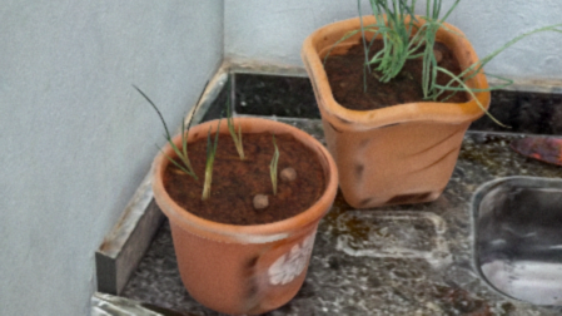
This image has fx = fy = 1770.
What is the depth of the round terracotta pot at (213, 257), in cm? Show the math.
Actual size: about 31.6 cm
Edge pixels: (227, 94), (270, 310)
Size in pixels = sqrt((270 - 227)^2 + (310 - 94)^2) = 220 px
Distance = focal length * actual size / size in pixels = 1770 * 31.6 / 220 = 254.2 cm
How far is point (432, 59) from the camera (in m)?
2.64
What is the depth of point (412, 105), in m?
2.57
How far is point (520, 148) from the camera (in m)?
2.87
